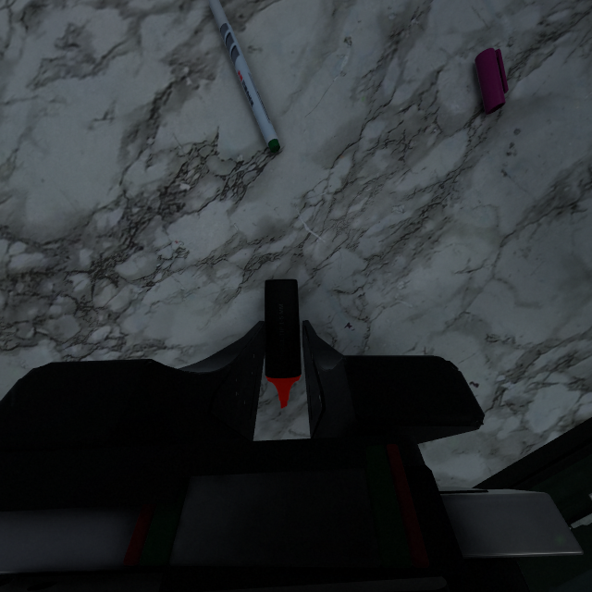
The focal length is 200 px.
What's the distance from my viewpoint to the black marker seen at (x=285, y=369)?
About 143 millimetres.
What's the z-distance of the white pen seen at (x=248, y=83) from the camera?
About 161 millimetres.
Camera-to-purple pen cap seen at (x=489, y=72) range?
About 161 millimetres.
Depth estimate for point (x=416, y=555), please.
About 19 millimetres.
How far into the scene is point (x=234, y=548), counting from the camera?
About 20 millimetres.
